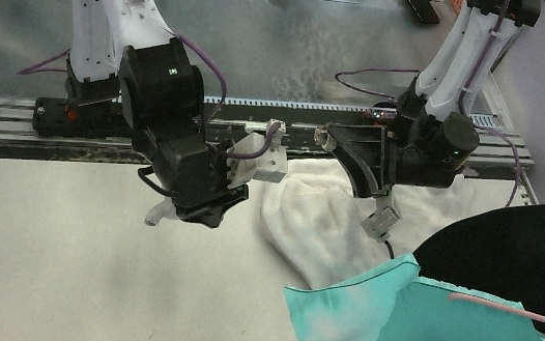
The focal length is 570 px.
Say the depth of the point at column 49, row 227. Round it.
roughly 0.91 meters

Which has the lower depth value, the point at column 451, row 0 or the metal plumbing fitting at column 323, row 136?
the metal plumbing fitting at column 323, row 136

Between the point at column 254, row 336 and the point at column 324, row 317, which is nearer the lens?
the point at column 324, row 317

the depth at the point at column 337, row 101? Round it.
roughly 1.22 meters

